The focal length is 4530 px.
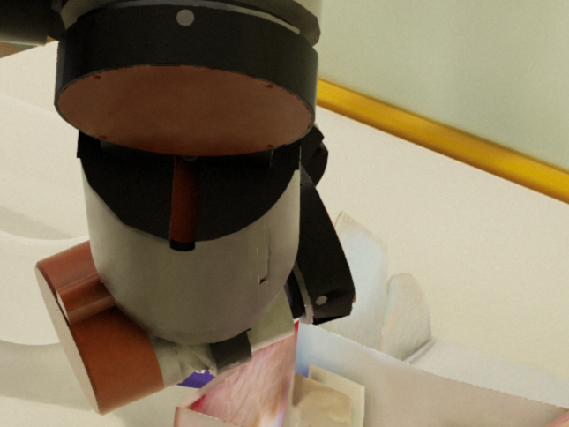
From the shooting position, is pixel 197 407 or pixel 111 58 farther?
pixel 197 407

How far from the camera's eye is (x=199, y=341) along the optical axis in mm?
2322

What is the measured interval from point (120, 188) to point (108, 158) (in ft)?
0.051

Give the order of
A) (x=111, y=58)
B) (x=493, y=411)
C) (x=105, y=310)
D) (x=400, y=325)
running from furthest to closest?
(x=400, y=325)
(x=493, y=411)
(x=105, y=310)
(x=111, y=58)

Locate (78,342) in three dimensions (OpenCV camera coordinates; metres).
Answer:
(-0.106, 0.067, 2.333)

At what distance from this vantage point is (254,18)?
2.061 metres

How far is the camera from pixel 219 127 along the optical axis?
2.118 meters

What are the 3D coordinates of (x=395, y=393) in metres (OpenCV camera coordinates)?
(0.063, 0.102, 2.560)

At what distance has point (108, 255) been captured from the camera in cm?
223.5

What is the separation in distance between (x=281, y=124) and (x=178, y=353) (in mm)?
269

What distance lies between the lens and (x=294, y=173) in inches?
85.46

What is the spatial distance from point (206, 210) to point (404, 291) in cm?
58.1

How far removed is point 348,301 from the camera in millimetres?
2375

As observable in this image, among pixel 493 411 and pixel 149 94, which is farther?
pixel 493 411

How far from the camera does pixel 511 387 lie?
272.0cm

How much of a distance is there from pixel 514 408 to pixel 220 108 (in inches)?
19.18

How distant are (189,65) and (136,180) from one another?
0.135m

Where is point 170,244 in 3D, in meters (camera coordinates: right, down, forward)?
(-0.054, 0.015, 2.168)

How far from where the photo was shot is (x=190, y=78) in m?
2.060

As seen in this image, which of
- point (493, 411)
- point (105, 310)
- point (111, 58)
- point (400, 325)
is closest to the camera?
point (111, 58)

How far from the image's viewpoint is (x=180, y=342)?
2.323 metres

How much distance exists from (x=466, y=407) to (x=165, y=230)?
1.397 ft
